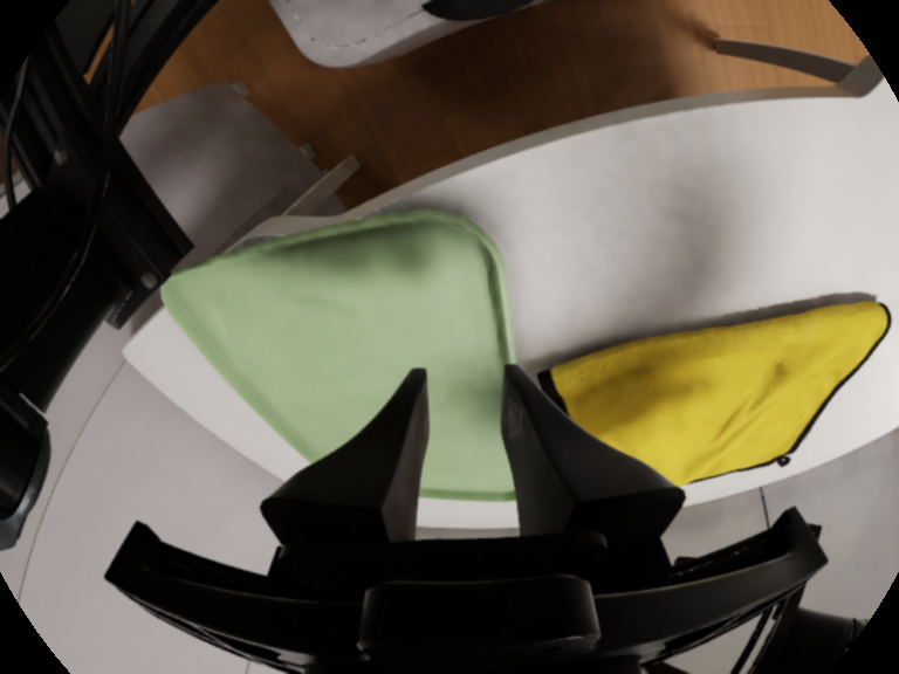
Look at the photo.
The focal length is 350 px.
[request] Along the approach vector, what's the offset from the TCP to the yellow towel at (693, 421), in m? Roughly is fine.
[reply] 0.08 m in the pointing direction.
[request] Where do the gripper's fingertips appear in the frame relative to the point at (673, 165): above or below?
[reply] The gripper's fingertips appear below the point at (673, 165) in the frame.
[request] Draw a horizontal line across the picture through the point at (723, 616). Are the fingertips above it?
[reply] Yes.
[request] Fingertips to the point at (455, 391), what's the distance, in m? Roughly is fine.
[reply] About 0.14 m straight-line.
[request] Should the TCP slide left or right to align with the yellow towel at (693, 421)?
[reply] I'd say right.
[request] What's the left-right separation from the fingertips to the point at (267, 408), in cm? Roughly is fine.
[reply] It comes to 20 cm to the left.
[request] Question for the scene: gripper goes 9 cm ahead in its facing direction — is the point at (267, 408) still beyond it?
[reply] Yes
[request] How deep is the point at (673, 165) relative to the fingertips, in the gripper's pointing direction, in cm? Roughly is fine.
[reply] Looks like 4 cm.
